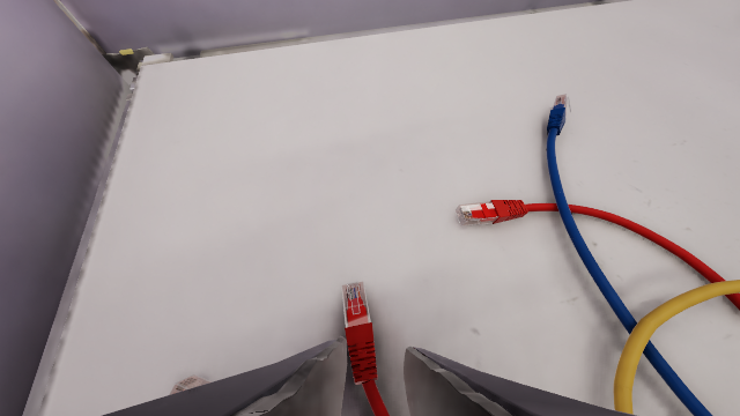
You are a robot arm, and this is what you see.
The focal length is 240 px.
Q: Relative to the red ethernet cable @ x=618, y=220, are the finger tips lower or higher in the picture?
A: lower
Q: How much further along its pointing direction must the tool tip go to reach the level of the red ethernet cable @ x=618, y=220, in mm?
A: 77 millimeters
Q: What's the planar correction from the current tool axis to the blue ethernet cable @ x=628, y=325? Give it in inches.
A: right: 4.7 inches, down: 0.8 inches
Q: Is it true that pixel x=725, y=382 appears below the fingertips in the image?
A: yes
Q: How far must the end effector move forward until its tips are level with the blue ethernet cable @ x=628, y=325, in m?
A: 0.026 meters
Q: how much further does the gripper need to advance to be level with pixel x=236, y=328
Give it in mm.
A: 32 millimeters
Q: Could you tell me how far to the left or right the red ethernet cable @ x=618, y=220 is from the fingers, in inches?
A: right: 6.1 inches
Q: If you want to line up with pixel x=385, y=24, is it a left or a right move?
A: right
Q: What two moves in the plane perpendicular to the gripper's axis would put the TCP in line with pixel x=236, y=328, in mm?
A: left: 69 millimeters, down: 30 millimeters
